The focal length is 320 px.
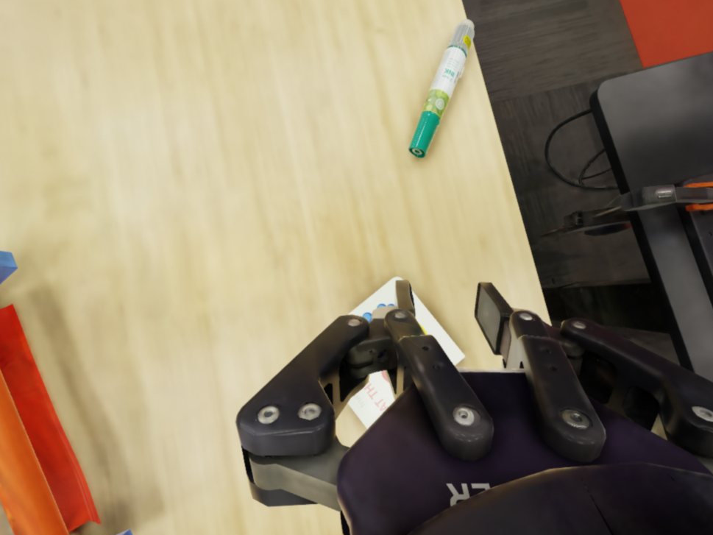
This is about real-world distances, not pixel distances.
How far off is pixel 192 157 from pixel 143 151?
4.6 centimetres

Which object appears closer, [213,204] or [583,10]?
[213,204]

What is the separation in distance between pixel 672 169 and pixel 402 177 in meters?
0.312

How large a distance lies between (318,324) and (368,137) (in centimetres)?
17.7

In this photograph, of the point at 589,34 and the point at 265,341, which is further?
the point at 589,34

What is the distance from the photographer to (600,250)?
3.270 feet

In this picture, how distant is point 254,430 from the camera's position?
76 mm

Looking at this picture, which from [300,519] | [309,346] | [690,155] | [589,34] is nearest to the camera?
[309,346]

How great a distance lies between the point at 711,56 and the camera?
322mm

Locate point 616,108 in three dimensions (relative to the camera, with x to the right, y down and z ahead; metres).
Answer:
(0.298, -0.181, 0.330)

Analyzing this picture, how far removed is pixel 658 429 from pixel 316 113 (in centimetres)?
31.7

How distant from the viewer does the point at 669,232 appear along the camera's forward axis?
1.016ft

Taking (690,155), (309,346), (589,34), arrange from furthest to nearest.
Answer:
(589,34), (690,155), (309,346)

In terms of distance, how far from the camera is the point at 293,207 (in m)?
0.296

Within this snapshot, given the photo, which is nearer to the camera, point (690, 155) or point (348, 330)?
point (348, 330)

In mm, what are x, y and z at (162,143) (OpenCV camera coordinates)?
(-176, -115, 315)

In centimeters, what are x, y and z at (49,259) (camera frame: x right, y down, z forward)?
(-27.0, -0.7, 31.3)

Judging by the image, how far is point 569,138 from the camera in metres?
1.050

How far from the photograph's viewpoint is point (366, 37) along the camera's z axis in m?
0.306

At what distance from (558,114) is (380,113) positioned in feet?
3.677

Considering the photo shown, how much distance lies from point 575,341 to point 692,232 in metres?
0.344

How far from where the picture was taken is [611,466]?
0.036 m

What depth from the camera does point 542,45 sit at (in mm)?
1098
